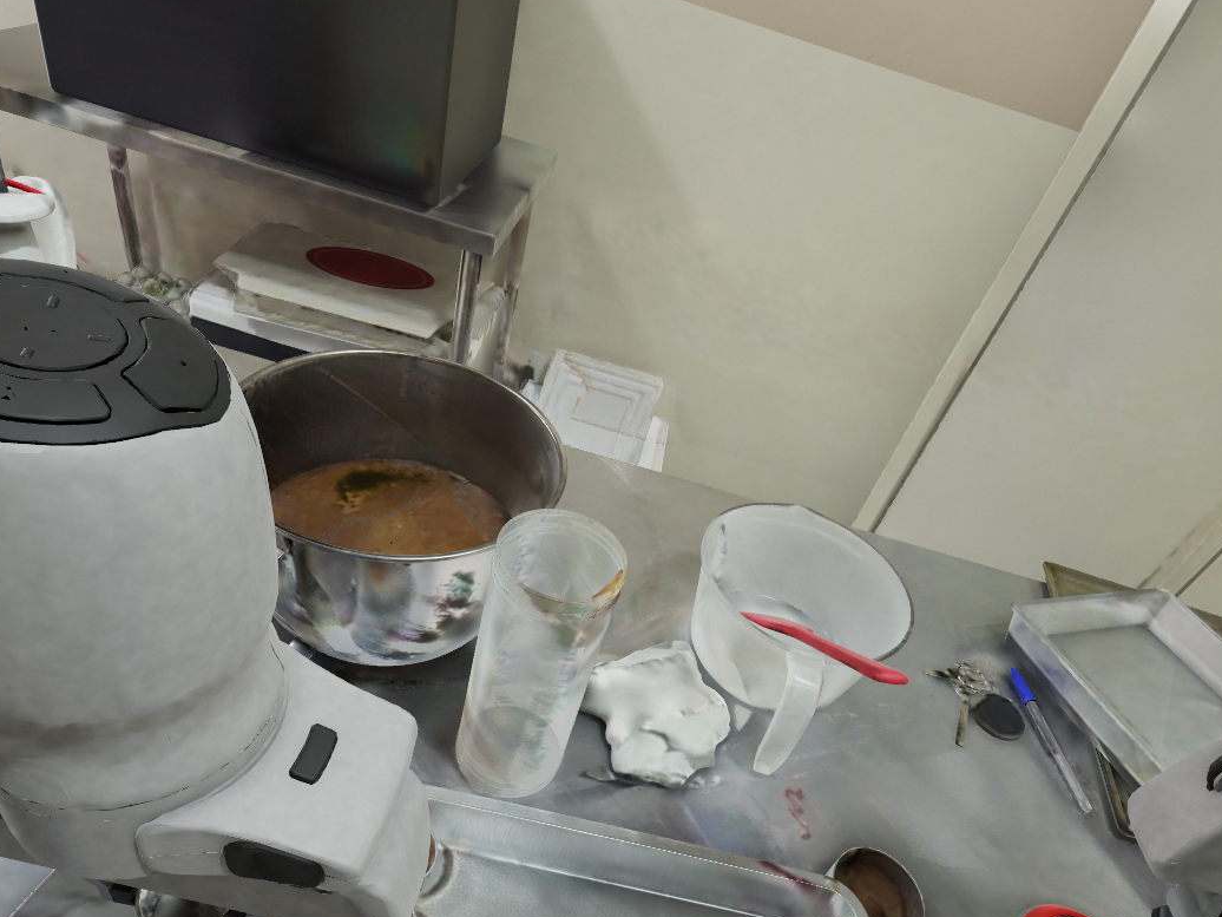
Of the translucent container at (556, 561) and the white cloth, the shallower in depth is the translucent container.
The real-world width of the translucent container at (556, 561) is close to 7.2 centimetres.
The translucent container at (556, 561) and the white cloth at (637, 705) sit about 15.9 centimetres from each other.
